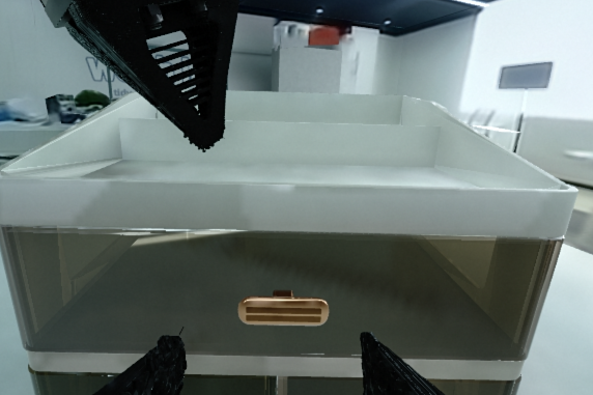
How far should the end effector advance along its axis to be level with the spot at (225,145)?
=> about 106 mm
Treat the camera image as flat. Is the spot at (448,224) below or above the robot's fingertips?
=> above
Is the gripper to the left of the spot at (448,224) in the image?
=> yep
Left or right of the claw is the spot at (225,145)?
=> left
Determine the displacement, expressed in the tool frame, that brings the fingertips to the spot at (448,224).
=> right by 64 mm, up by 35 mm and forward by 19 mm
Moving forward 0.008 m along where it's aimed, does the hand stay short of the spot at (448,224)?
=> yep
